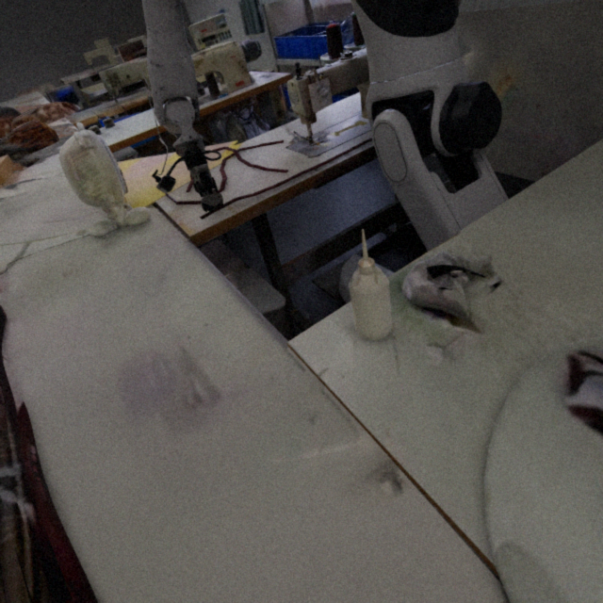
Prompt: Tell me the distance from the camera to the squeeze bottle @ x=366, y=307. (Unit: centimeters) Just the number.
Response: 58.9

Prompt: Tell me how far into the scene pixel x=324, y=149 sits, measured from the camera. (Unit: centimeters) Just the number.
Response: 131.6

Prompt: Find the depth of pixel x=510, y=324. (Unit: centimeters) Just the number.
Response: 60.8

